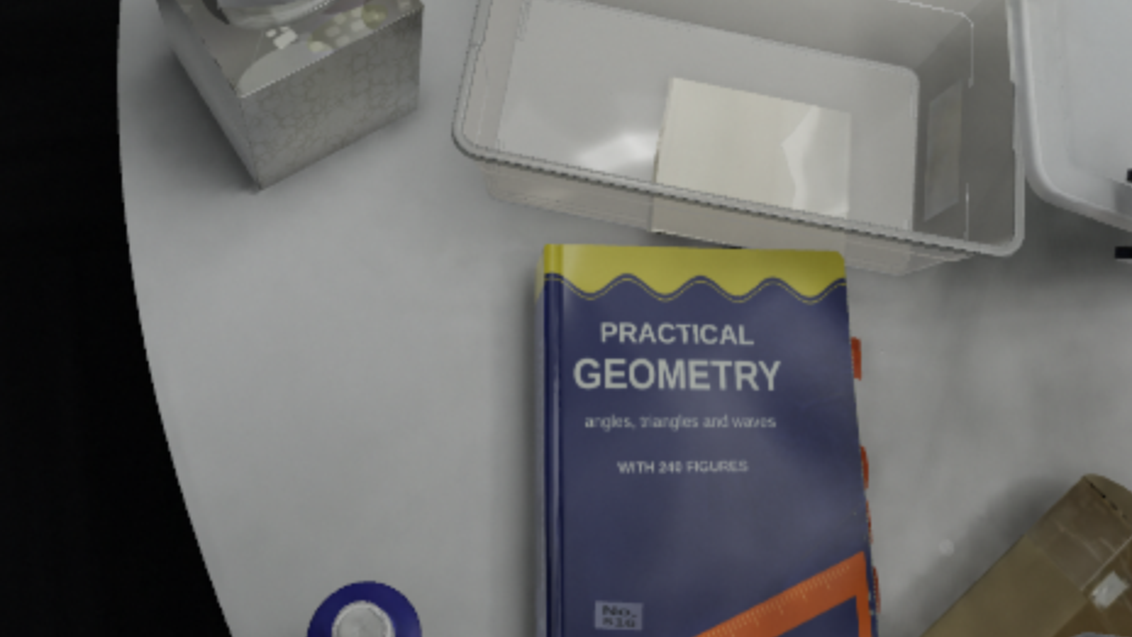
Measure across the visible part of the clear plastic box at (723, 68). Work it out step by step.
True size ~ 32.8 cm
Endpoints: (473, 19), (1019, 128)
Size in pixels = sqrt((1019 - 473)**2 + (128 - 19)**2) = 557 px
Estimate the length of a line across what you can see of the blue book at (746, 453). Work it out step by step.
True size ~ 19.0 cm
Endpoints: (534, 453), (866, 453)
Size in pixels = 866 - 534 = 332 px
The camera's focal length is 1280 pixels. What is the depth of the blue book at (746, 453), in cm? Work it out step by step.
Depth = focal length * true size / size in pixels = 1280 * 19.0 / 332 = 73.3 cm
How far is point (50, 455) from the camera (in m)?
1.378
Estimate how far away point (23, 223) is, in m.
1.463
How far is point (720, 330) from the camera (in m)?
0.748
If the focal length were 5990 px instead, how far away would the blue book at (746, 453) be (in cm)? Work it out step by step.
Depth = focal length * true size / size in pixels = 5990 * 19.0 / 332 = 342.8 cm
